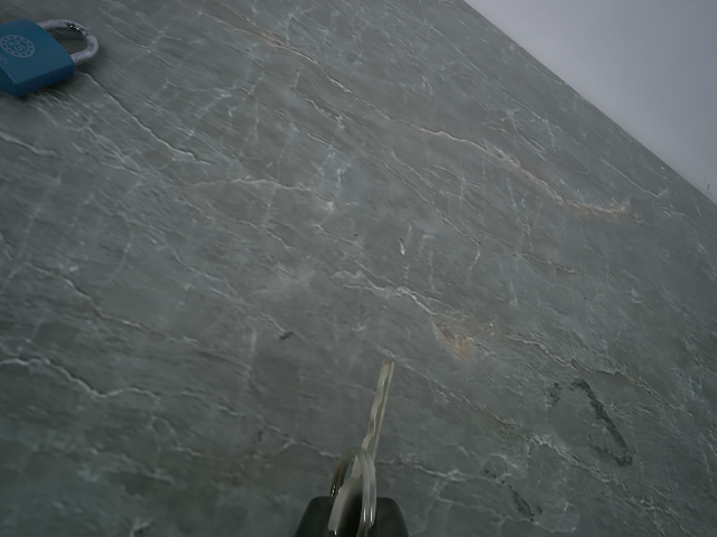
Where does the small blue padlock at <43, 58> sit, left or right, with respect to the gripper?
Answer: left
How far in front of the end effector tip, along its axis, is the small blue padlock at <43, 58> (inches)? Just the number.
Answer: 5.2
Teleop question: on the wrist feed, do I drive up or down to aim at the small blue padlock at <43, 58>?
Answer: up
